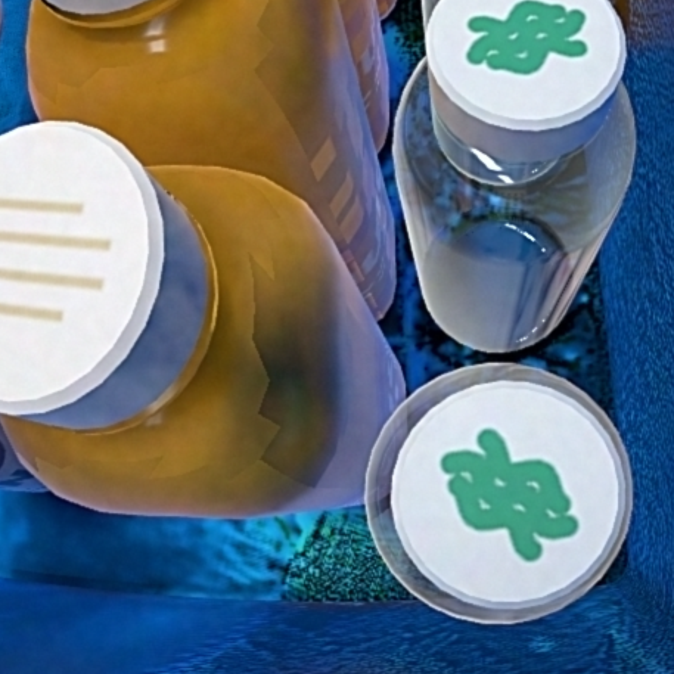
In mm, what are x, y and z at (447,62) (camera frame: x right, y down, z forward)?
(20, -52, 141)

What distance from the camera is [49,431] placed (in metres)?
0.122

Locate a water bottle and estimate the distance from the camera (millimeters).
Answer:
[542, 98], 136 millimeters

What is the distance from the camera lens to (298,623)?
0.879 feet

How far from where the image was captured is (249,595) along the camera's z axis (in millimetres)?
310

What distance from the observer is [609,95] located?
0.136 m

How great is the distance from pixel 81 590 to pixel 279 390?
0.775 feet

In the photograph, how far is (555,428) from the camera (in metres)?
0.130

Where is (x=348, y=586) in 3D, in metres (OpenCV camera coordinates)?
(0.002, 0.100, 0.306)

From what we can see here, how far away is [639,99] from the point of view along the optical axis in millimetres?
221

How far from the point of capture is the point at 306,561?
0.311 meters

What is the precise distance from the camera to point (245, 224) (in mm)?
127
